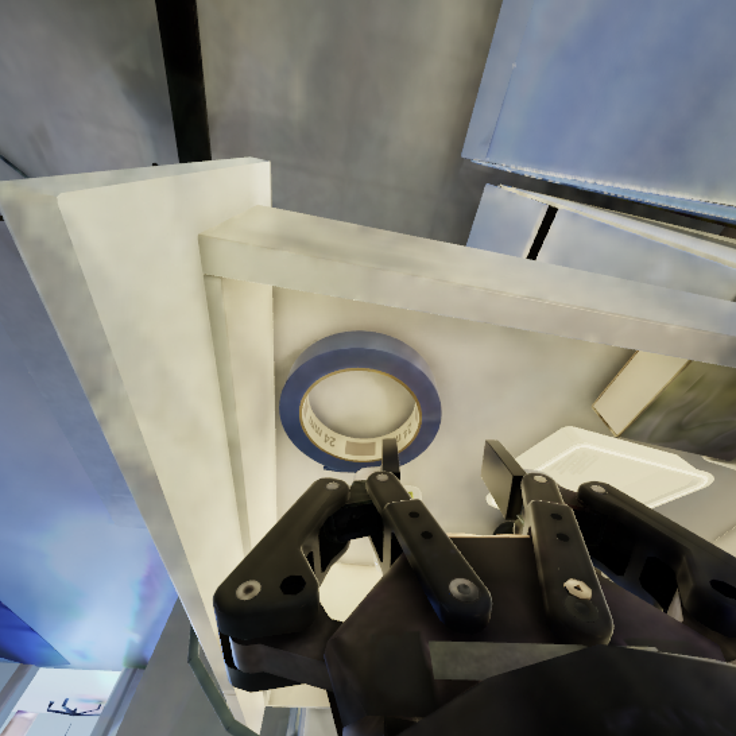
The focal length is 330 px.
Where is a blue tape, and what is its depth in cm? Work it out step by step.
Location: (309, 427)
Opposite edges: (279, 412), (437, 389)
Span in the image = √((437 - 279)² + (412 - 389)²) = 160 px
Physical span ≈ 10.3 cm
Distance from the camera = focal length · physical span / span in the image = 330 · 10.3 / 160 = 21.2 cm
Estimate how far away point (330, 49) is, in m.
0.64
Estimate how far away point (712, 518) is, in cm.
33.9
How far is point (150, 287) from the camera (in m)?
0.09
